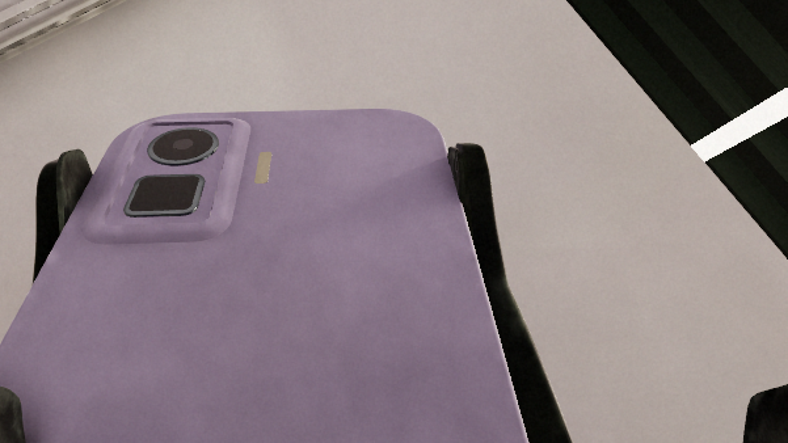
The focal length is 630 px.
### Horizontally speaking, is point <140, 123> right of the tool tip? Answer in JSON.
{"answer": false}

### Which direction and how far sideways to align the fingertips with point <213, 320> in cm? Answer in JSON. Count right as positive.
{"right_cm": -2.6}

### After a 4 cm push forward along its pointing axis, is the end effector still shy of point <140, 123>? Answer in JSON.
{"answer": true}

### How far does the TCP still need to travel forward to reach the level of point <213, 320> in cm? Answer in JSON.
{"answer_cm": 2.2}

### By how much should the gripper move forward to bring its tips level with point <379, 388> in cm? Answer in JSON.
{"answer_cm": 1.0}

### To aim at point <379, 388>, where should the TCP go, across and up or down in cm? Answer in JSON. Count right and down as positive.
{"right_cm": 0.0, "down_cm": 1.1}

